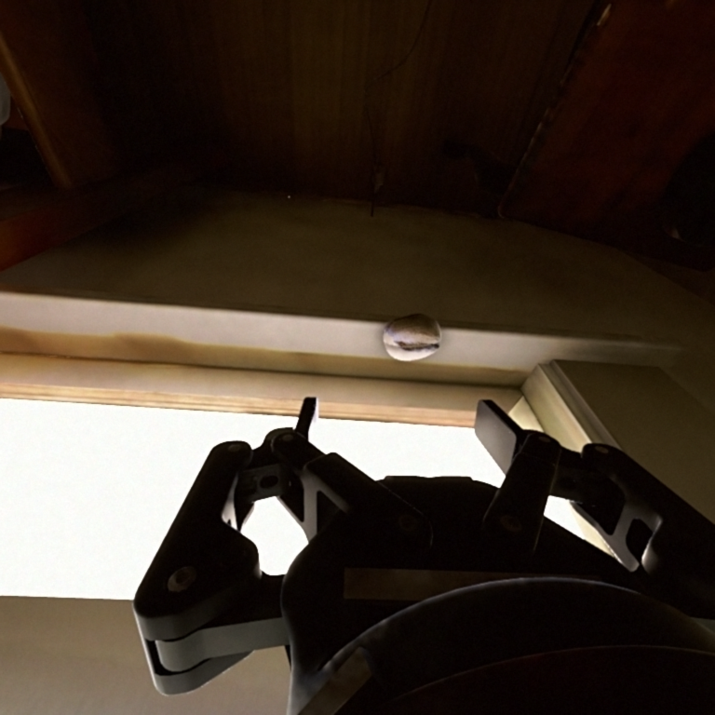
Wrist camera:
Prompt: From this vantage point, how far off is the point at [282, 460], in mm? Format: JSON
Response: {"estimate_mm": 106}

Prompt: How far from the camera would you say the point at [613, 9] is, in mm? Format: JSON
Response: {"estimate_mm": 296}

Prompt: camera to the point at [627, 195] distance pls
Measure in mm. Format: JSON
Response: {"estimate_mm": 402}

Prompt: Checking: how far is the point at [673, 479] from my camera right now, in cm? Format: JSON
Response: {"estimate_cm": 24.4}

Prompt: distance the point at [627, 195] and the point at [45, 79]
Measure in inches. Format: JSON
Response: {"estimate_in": 28.2}

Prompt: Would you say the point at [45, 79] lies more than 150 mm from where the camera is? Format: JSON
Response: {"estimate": true}

